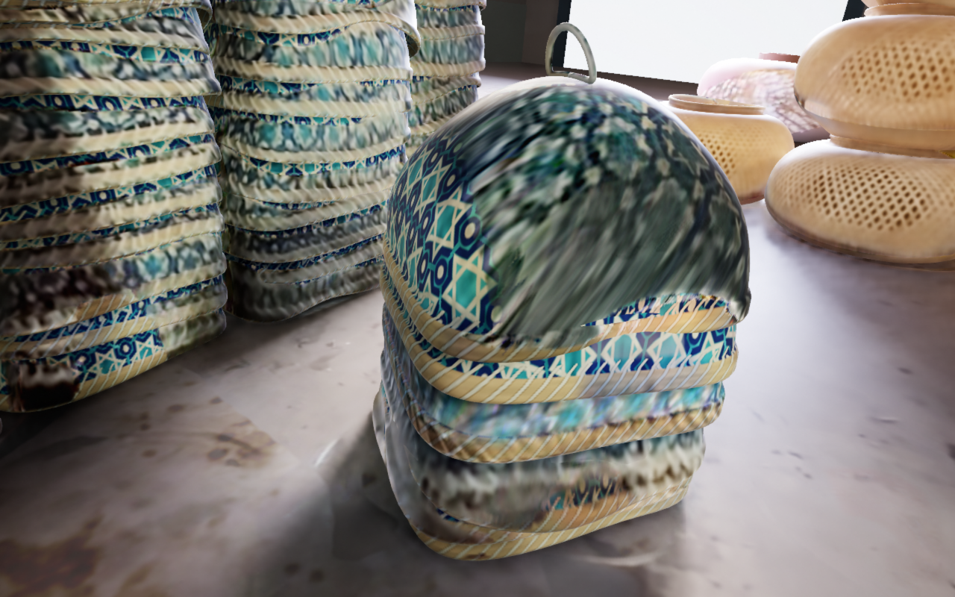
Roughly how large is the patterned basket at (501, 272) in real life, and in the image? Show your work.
True size ≈ 18.6 cm
Edges: (443, 352), (694, 134)
Size in the image = sqrt((694 - 443)^2 + (352 - 134)^2) = 332 px
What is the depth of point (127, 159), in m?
0.496
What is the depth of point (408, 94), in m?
0.696
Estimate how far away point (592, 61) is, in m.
0.342
